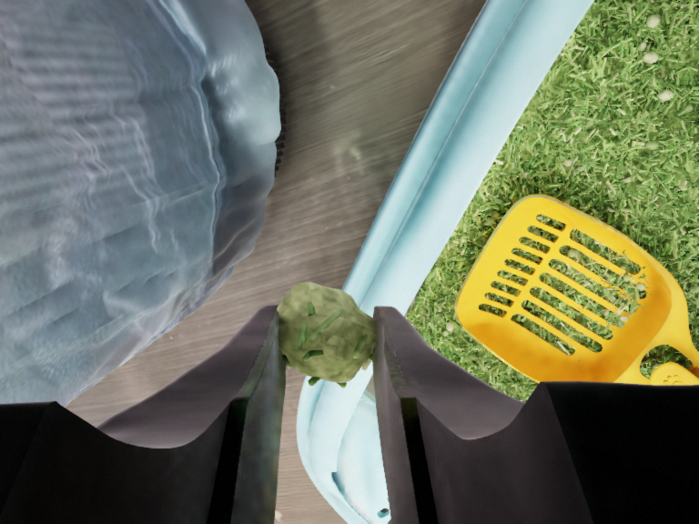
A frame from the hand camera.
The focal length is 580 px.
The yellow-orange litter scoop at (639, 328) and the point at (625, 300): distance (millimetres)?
about 19 mm
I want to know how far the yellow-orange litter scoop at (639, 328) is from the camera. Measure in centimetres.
about 34.5 cm
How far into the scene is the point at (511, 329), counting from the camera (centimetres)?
about 37.9 cm
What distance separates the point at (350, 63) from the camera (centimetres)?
about 39.6 cm
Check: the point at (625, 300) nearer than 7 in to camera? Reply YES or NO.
NO
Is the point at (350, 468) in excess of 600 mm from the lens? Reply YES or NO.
NO
